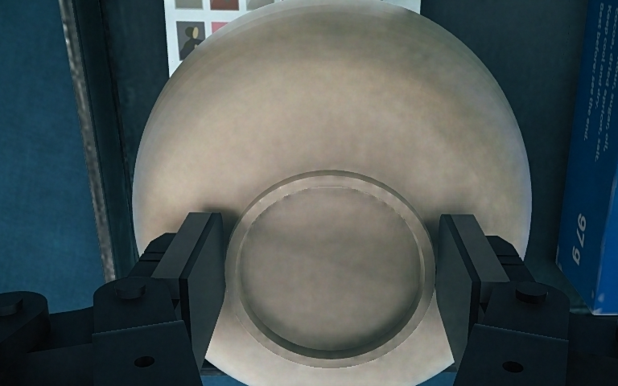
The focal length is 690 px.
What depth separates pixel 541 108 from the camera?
0.933 feet

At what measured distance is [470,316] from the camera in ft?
0.396

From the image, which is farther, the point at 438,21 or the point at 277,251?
the point at 438,21

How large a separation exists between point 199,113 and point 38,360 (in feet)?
0.243

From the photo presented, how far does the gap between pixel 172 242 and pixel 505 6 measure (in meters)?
0.187

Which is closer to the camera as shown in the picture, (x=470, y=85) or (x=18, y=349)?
(x=18, y=349)

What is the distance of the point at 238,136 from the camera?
156 mm

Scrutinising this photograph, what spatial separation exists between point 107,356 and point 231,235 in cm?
7.1

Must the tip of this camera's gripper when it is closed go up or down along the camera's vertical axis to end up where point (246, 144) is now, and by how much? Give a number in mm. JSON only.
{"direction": "up", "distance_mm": 26}

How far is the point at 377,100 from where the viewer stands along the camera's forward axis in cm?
15.5

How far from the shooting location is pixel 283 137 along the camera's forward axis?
0.504ft

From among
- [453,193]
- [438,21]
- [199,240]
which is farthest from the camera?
[438,21]

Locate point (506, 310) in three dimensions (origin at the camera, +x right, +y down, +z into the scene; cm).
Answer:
(3.0, 1.8, 10.7)

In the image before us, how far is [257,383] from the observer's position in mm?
180

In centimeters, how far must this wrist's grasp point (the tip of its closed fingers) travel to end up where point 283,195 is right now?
1.8

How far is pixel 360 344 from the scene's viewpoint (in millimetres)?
164

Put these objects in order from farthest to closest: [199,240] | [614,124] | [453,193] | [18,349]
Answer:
[614,124], [453,193], [199,240], [18,349]

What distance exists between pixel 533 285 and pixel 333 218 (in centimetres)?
5.4

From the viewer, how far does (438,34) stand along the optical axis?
0.182 metres

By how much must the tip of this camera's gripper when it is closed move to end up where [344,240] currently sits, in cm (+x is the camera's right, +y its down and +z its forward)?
(0.3, -0.4, 0.2)

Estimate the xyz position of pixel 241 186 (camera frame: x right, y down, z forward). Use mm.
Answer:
(-15, -1, 155)

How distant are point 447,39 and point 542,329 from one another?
10.3 cm

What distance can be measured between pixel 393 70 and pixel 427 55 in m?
0.013

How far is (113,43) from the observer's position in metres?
0.277

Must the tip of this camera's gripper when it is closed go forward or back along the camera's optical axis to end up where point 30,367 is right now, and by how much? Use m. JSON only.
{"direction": "back", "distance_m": 0.048}

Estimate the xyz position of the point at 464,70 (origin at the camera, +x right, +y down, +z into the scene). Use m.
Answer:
(0.039, -0.031, 0.173)

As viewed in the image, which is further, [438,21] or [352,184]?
[438,21]
